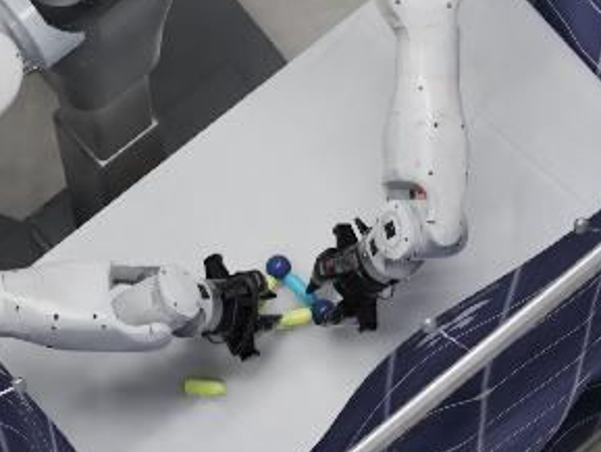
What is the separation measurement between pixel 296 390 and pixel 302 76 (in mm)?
450

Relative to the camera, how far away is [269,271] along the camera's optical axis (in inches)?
148.53

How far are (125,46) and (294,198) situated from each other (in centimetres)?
39.0

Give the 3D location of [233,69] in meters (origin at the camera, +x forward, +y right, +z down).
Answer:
(4.630, -0.110, -0.257)

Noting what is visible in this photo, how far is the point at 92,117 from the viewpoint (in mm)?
3807

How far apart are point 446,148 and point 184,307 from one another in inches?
14.95

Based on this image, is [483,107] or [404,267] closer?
[404,267]

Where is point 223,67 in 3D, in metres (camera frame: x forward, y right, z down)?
(4.631, -0.127, -0.261)

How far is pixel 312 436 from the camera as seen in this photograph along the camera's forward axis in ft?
12.227

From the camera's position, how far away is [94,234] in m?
3.816

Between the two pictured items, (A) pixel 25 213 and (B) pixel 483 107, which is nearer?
(B) pixel 483 107

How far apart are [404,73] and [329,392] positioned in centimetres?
48.3

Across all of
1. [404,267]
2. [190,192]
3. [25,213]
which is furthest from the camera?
[25,213]

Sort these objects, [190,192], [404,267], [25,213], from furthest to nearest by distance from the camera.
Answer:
[25,213]
[190,192]
[404,267]

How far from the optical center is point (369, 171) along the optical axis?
384.6cm

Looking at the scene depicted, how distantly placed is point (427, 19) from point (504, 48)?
0.440 m

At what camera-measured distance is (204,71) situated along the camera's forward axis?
182.36 inches

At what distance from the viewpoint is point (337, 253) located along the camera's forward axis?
365.4cm

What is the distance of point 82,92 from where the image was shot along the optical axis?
3.645 m

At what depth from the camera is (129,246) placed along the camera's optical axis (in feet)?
12.503

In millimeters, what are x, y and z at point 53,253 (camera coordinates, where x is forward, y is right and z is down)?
(3808, -336, 37)

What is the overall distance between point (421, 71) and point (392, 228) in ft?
0.648
